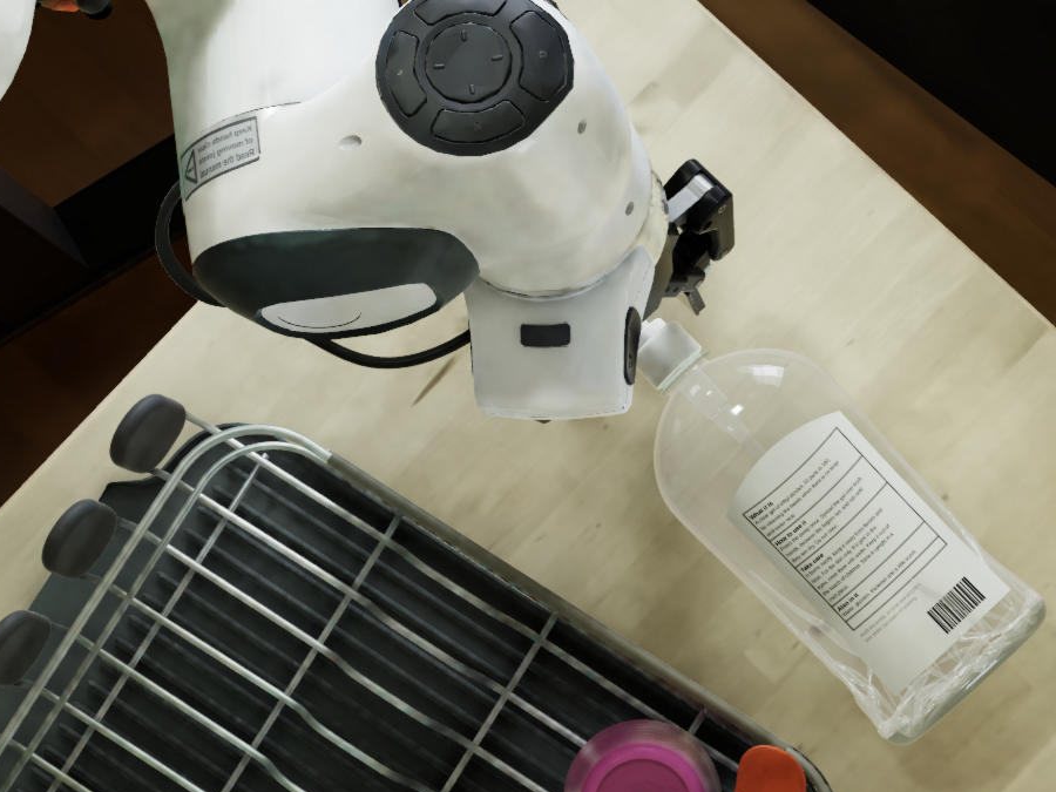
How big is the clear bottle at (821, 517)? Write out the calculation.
Actual span ≈ 21.0 cm
Opposite edges: (679, 365), (979, 685)
Span in pixels = √((979 − 679)² + (685 − 365)²) = 439 px
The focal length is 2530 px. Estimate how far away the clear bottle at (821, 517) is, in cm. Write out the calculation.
Distance = focal length × actual span / span in pixels = 2530 × 21.0 / 439 = 121.0 cm
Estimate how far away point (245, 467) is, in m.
1.271
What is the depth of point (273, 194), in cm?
94.7
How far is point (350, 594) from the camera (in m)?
1.233
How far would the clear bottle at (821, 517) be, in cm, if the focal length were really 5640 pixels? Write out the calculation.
Distance = focal length × actual span / span in pixels = 5640 × 21.0 / 439 = 269.8 cm
